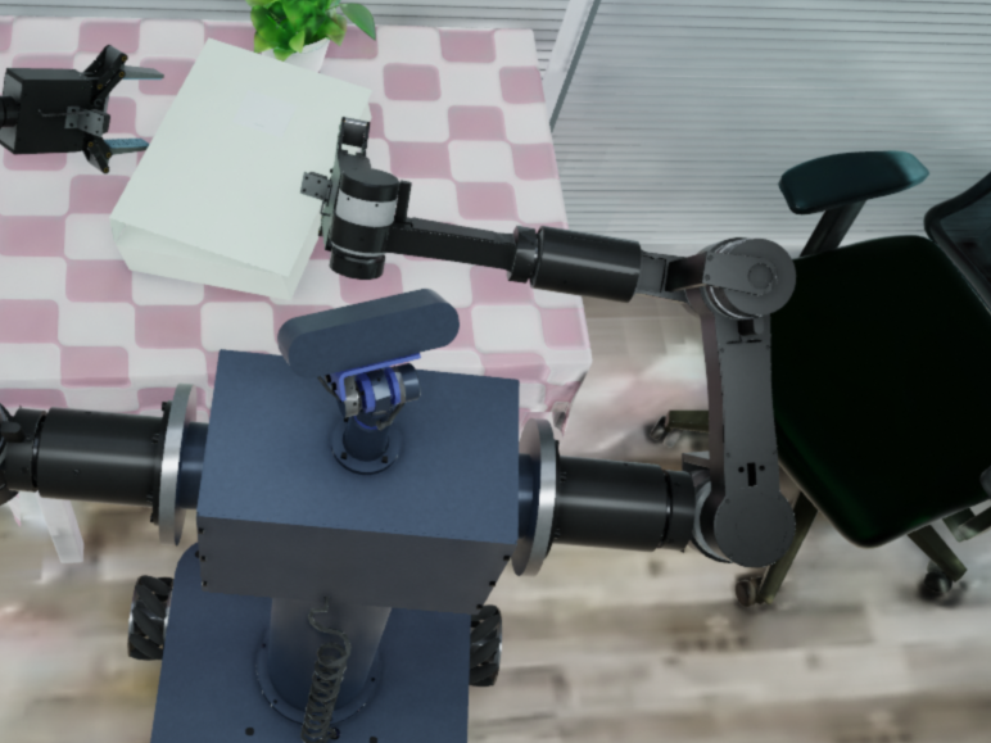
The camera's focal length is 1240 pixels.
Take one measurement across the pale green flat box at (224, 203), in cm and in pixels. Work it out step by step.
True span ~ 33.7 cm
Opposite edges: (190, 281), (286, 62)
Span in the image = sqrt((286 - 190)**2 + (281 - 62)**2) = 239 px
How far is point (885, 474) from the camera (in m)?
2.013
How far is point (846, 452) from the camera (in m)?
2.024
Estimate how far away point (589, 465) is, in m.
1.294
